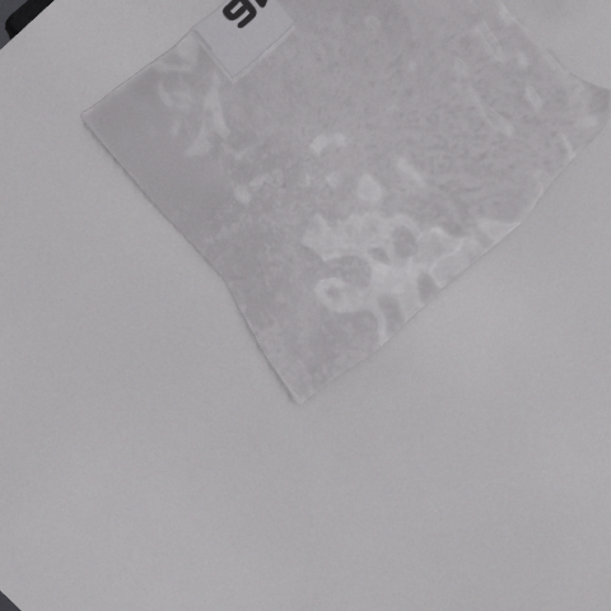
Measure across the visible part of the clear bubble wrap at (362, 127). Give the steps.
Real span ≈ 24.7 cm
Endpoints: (201, 254), (511, 11)
Span in pixels = √((511 - 201)² + (254 - 11)²) = 394 px
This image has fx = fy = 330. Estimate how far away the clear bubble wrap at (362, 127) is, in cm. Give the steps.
Distance from the camera = focal length × real span / span in pixels = 330 × 24.7 / 394 = 20.7 cm
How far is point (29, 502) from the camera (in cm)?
18.4
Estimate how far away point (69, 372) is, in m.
0.19
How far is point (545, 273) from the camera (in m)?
0.20
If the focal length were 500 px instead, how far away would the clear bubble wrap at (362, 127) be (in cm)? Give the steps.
Distance from the camera = focal length × real span / span in pixels = 500 × 24.7 / 394 = 31.3 cm
